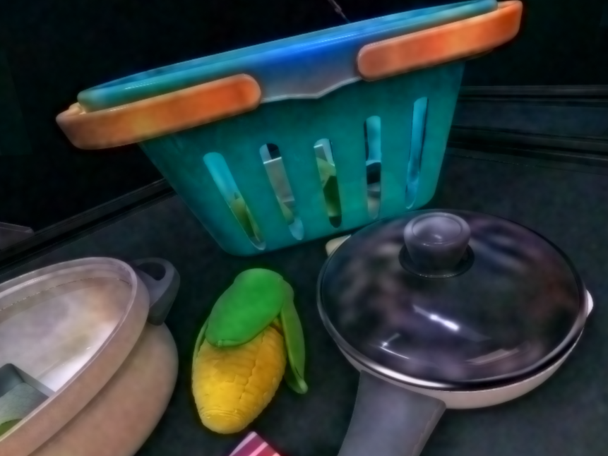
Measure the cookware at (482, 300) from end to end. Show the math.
Real size ~ 11.1 cm
Endpoints: (316, 300), (588, 300)
Apparent size = 588 - 316 = 272 px
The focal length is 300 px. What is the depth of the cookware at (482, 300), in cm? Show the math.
Depth = focal length * real size / apparent size = 300 * 11.1 / 272 = 12.2 cm
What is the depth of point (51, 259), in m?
0.304
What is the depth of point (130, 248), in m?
0.292
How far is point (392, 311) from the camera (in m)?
0.121
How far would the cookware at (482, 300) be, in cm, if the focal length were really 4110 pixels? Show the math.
Depth = focal length * real size / apparent size = 4110 * 11.1 / 272 = 167.7 cm
